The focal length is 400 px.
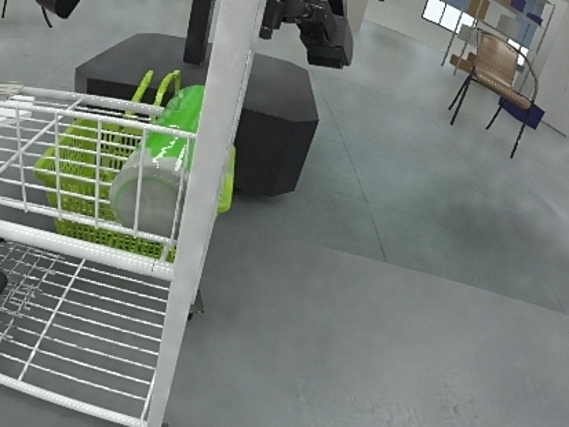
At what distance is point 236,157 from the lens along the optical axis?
37.20 inches

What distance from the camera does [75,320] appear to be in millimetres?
588

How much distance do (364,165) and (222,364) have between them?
3.298 feet

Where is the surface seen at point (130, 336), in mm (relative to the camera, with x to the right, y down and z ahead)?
(-249, 200, 602)

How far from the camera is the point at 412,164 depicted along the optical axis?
5.379ft

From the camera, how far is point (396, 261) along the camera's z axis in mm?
1027

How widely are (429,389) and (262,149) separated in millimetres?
628

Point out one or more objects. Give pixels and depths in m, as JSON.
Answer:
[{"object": "white rack", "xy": [205, 171], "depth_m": 0.208}]

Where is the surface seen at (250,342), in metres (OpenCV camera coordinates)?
(-0.056, 0.223, 0.676)

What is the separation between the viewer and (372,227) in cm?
111.8

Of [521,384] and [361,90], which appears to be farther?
[361,90]

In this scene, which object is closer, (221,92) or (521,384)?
(221,92)

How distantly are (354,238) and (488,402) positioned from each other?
20.44 inches

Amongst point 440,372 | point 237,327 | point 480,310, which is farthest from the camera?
point 480,310

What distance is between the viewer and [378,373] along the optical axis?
710 millimetres

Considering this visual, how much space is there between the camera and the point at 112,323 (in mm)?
611

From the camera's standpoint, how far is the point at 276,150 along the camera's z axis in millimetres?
934

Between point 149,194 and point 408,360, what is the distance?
0.69 m
